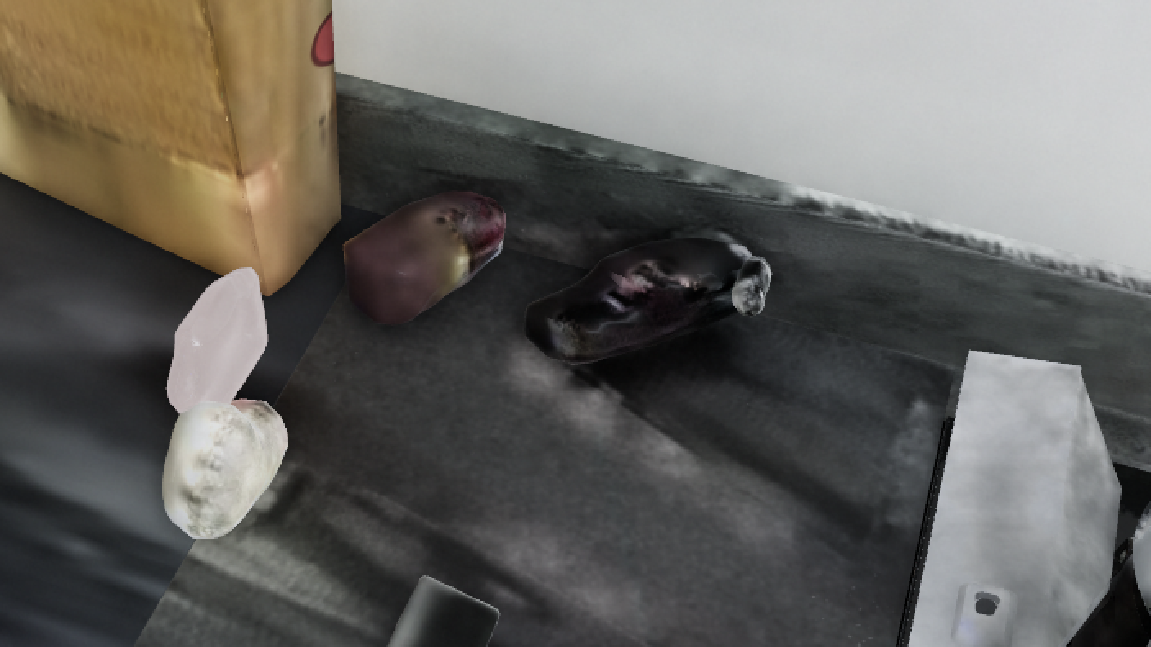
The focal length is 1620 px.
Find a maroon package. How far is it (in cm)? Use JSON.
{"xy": [410, 272], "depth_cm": 99.9}
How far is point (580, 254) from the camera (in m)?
1.07
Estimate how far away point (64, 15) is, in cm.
98.3
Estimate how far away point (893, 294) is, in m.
0.99
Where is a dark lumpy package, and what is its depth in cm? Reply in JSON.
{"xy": [729, 282], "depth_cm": 99.3}
